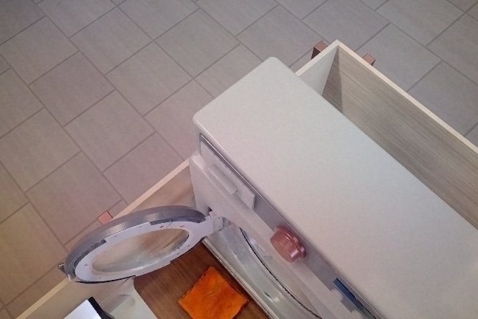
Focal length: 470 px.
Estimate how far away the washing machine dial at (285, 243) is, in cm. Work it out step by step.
True span ≈ 4.6 cm
Edges: (275, 233), (301, 259)
Span in pixels = √((301 - 275)² + (259 - 233)²) = 37 px
Distance = focal length × true span / span in pixels = 470 × 4.6 / 37 = 58.4 cm
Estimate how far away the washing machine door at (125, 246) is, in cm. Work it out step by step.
True span ≈ 25.8 cm
Edges: (59, 269), (210, 219)
Span in pixels = √((210 - 59)² + (269 - 219)²) = 159 px
Distance = focal length × true span / span in pixels = 470 × 25.8 / 159 = 76.3 cm
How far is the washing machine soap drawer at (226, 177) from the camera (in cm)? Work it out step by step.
True span ≈ 10.0 cm
Edges: (201, 151), (253, 205)
Span in pixels = √((253 - 201)² + (205 - 151)²) = 75 px
Distance = focal length × true span / span in pixels = 470 × 10.0 / 75 = 62.7 cm
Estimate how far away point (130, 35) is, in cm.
236.0
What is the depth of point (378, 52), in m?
2.236
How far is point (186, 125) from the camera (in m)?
2.128
